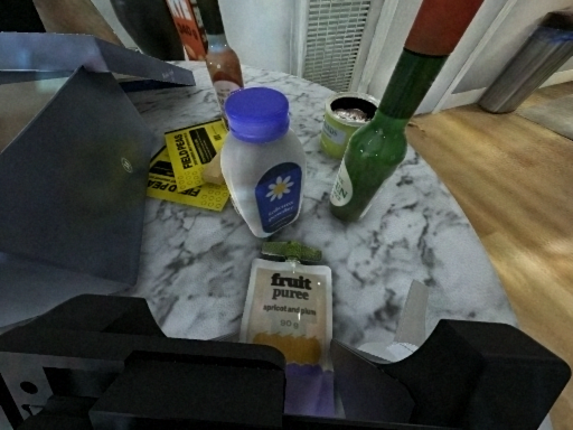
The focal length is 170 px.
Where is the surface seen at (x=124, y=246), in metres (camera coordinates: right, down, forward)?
(-0.160, 0.032, 0.172)

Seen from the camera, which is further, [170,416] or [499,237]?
[499,237]

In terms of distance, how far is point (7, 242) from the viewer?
0.095m

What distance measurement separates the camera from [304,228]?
0.212m

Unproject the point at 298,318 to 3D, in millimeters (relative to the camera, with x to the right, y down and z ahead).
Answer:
(9, 83, 139)

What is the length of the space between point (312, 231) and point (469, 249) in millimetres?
178

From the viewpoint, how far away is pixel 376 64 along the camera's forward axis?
1.210 meters

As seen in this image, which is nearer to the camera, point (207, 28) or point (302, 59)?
point (207, 28)

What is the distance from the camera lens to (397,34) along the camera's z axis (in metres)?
1.110

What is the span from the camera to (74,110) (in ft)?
0.514

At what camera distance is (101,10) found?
0.689m

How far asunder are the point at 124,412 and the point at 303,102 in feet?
1.488

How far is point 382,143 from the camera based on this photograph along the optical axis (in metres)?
0.132

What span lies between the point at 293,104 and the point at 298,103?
0.43 inches

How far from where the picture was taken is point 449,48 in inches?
3.51

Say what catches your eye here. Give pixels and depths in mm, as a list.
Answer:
- green sauce bottle (359, 176): 155 mm
- white bottle (264, 167): 120 mm

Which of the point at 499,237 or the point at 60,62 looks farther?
the point at 499,237

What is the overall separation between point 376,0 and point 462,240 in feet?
4.736
